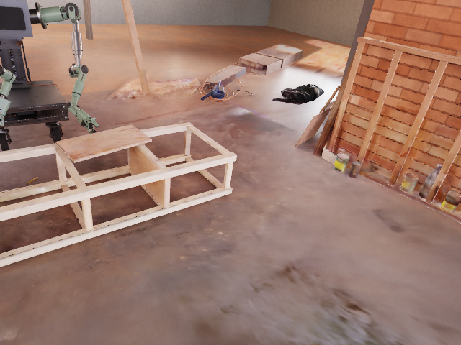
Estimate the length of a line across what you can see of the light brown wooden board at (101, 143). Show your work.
True size ≈ 51.7 cm
Opposite edges: (64, 152), (144, 133)
Apparent size = sqrt((144 - 64)^2 + (152 - 133)^2) = 82 px
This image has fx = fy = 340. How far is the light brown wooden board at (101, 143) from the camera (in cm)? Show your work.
Depth = focal length * true size / apparent size = 340 * 51.7 / 82 = 214.4 cm
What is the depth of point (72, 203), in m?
2.012
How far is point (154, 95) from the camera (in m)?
3.866
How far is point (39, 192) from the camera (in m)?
2.094
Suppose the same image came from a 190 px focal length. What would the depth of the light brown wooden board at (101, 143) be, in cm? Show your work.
Depth = focal length * true size / apparent size = 190 * 51.7 / 82 = 119.8 cm
